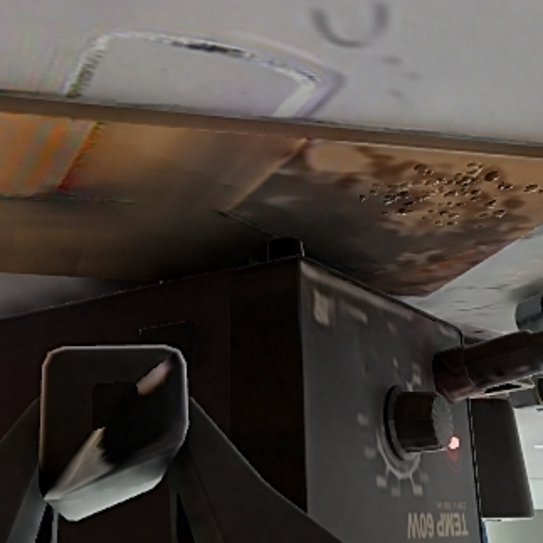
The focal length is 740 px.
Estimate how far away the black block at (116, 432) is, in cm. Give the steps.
True span: about 1.8 cm
Endpoints: (40, 432), (186, 432)
Apparent span = 186 - 40 = 146 px
Depth = focal length * true span / apparent span = 740 * 1.8 / 146 = 9.1 cm
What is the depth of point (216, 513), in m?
0.075
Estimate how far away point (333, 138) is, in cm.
16.6
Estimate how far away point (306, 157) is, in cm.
17.2
